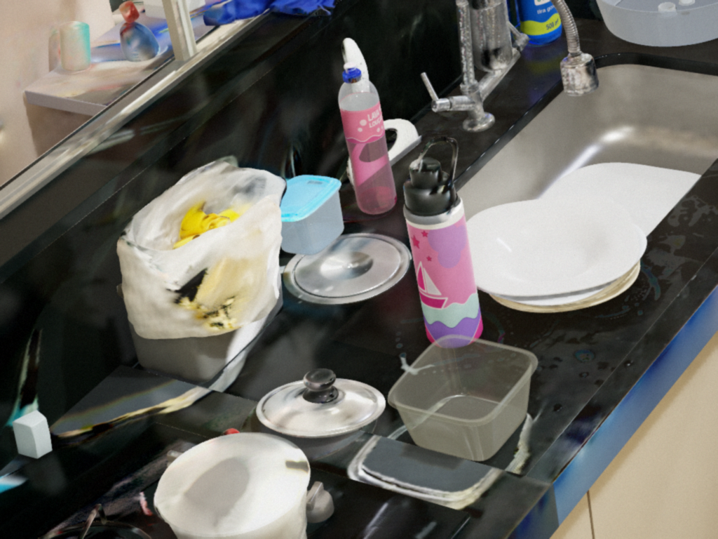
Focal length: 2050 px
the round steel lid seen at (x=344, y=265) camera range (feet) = 9.1
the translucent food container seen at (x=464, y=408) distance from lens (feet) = 8.1
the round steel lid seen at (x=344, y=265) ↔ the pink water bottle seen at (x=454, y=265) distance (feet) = 1.0
